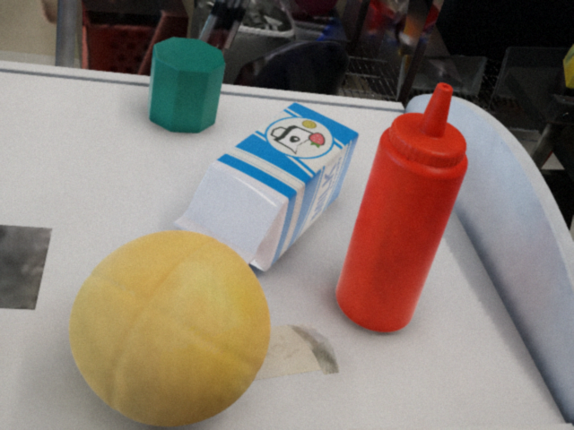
How much is the width of the yellow ball? Tell me briefly. 6.3 centimetres or so.
Does the width of the green block exceed 9 centimetres? no
what is distance of the red squeeze bottle to the camera
Tell me briefly. Around 25.3 centimetres.
Is the width of the red squeeze bottle above 8.3 centimetres? no
